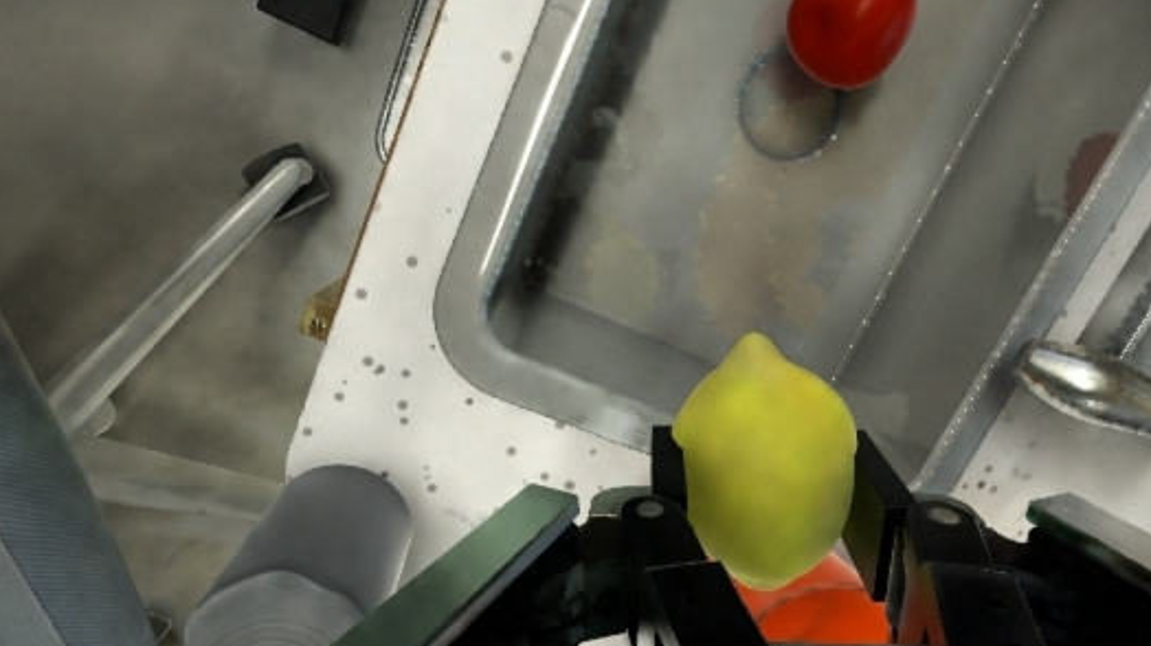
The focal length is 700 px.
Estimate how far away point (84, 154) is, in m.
0.674
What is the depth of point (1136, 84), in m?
0.217
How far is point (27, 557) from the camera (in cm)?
32.8
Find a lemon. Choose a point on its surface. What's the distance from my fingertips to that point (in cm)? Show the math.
Where the fingertips would meet: at (755, 457), depth ≈ 16.7 cm
Lemon: at (789, 515), depth ≈ 13.9 cm
Forward = object depth - fingertip depth = 13.9 - 16.7 = -2.8 cm
Right of the fingertips ≈ 0.2 cm
Down from the fingertips ≈ 0.8 cm
Total distance = √(forward² + right² + down²) = √((-2.8)² + 0.2² + 0.8²) = 2.9 cm
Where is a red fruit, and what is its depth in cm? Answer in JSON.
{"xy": [851, 34], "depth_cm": 22.2}
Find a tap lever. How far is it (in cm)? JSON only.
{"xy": [1121, 396], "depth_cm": 20.1}
